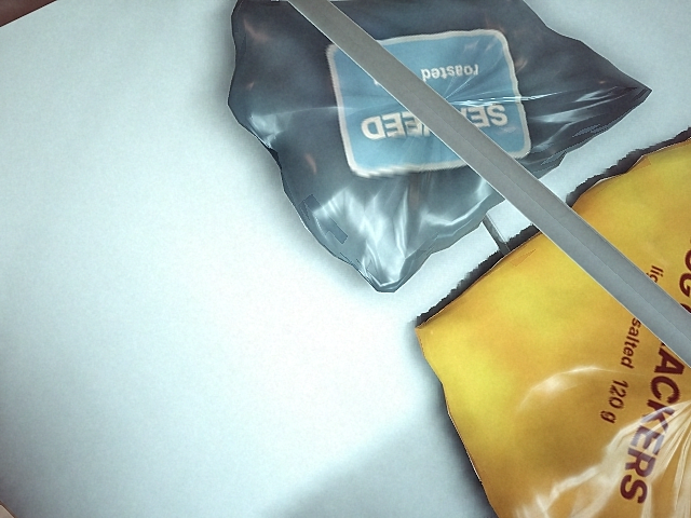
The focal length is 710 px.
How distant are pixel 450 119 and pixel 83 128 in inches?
5.40

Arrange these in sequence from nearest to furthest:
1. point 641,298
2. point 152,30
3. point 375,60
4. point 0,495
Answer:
point 641,298
point 375,60
point 0,495
point 152,30

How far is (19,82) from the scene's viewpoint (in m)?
0.222

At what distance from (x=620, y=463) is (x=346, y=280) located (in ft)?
0.335

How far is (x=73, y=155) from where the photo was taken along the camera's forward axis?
0.727 ft

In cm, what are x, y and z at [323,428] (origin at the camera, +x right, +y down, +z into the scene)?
(-0.7, 5.3, 22.3)

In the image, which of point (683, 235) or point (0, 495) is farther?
point (683, 235)

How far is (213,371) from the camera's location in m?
0.219

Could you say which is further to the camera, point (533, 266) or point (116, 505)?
point (533, 266)

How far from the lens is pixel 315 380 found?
22.4 cm

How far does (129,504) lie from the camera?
0.209 meters

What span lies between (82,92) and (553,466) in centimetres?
18.6

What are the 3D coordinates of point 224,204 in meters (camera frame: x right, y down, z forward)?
(-0.039, -0.017, 0.228)

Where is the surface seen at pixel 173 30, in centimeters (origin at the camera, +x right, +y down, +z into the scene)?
(-5.6, -7.5, 23.3)

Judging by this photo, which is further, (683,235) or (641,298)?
(683,235)

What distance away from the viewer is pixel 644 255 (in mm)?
235

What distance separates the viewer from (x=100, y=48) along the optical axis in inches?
8.98

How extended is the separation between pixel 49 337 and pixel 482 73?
157mm

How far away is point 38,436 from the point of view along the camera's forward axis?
208 millimetres

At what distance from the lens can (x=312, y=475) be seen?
0.721 feet

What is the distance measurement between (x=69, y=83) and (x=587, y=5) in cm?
18.4

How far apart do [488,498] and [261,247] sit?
104mm

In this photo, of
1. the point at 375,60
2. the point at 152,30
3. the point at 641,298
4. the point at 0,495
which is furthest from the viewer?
the point at 152,30
